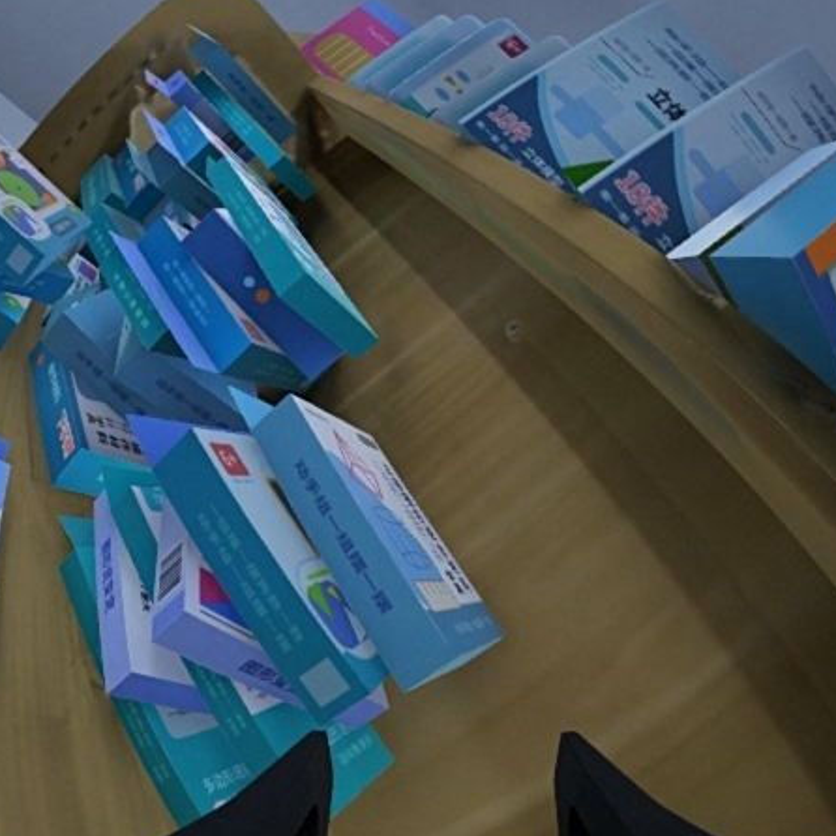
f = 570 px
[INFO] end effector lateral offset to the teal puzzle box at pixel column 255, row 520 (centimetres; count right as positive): -6.9
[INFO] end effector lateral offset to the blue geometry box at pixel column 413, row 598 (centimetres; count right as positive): -1.2
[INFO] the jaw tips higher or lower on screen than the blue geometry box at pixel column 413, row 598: lower
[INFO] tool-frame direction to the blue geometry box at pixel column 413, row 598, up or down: down
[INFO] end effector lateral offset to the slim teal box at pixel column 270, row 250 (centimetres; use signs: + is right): -9.5
